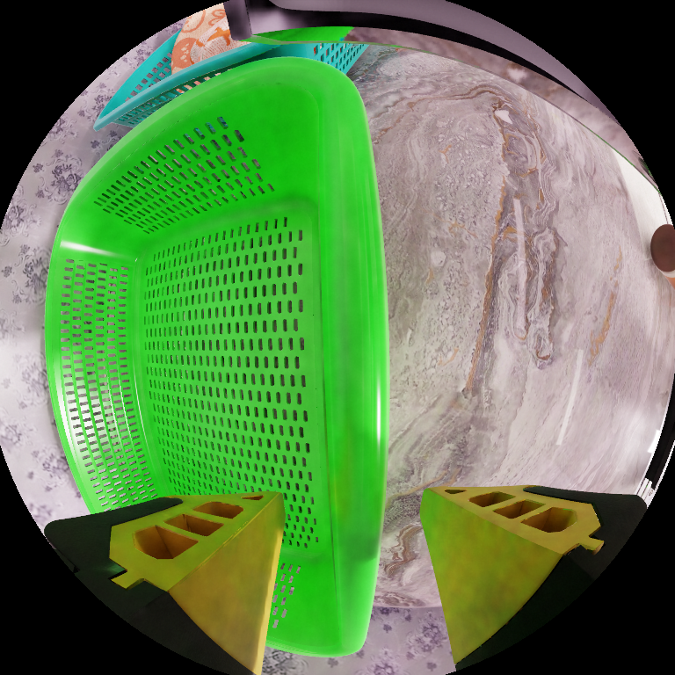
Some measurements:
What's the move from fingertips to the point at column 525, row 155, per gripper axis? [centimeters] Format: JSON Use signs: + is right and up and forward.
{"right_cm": 15.1, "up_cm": 21.0, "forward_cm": 5.3}
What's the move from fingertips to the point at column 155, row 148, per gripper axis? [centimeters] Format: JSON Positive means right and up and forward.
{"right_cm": -10.8, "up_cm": 16.4, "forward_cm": 1.3}
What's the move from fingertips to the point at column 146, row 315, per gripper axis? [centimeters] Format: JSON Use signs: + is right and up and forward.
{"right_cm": -18.8, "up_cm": 7.7, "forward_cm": 11.4}
